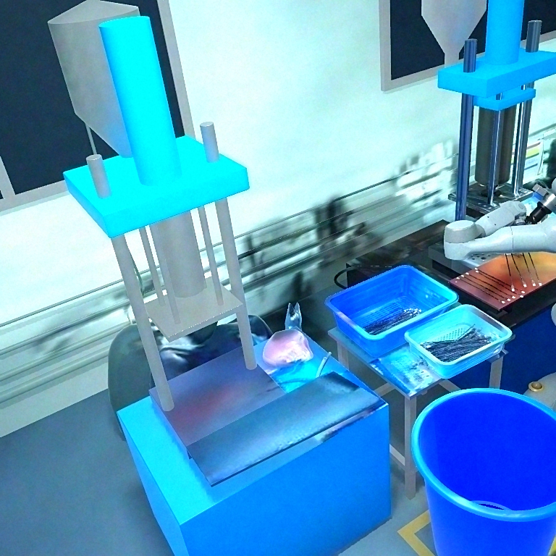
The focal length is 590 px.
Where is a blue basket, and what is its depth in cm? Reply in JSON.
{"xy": [380, 300], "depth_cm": 254.1}
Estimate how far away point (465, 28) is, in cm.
232.1
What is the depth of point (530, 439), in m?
2.100
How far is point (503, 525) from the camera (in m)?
1.752
